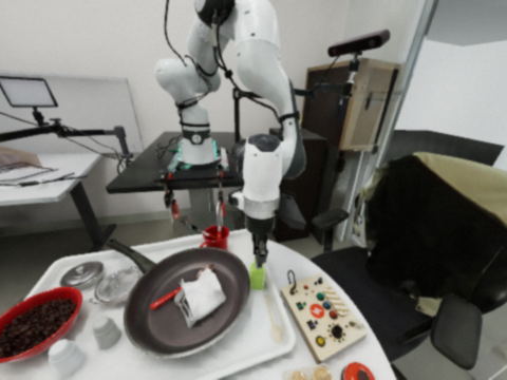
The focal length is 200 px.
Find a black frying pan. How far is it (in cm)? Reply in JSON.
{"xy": [156, 336], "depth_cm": 47.4}
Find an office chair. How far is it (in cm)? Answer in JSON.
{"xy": [420, 263], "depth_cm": 86.7}
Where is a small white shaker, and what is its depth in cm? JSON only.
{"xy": [63, 355], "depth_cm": 39.0}
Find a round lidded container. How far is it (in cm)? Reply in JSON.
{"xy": [116, 281], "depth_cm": 54.8}
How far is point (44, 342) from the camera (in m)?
0.408
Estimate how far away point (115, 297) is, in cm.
52.0
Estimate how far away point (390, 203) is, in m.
1.014
